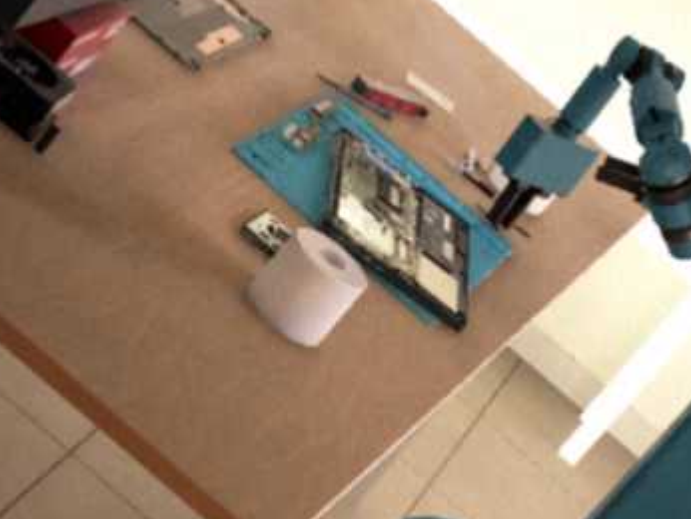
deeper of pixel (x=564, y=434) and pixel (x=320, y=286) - pixel (x=564, y=434)
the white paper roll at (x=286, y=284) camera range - 3.9 m
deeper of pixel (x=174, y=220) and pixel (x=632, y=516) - pixel (x=632, y=516)
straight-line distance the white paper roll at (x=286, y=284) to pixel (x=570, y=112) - 0.9 m
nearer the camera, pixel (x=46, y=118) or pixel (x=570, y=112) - pixel (x=46, y=118)
